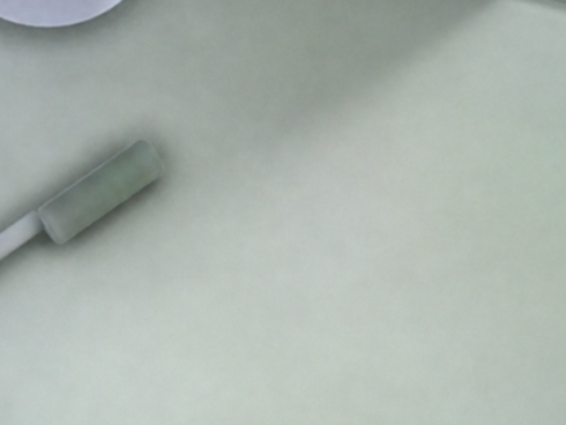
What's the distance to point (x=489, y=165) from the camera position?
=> 0.635 meters.
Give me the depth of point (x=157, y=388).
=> 0.604 meters.
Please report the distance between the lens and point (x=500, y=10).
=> 0.653 meters.
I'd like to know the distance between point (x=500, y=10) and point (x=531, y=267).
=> 0.081 meters.
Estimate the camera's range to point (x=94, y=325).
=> 0.609 meters.
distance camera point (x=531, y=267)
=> 0.625 meters.
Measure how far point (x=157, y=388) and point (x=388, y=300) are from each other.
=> 0.071 meters.
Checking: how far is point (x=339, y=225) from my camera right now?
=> 0.625 meters.
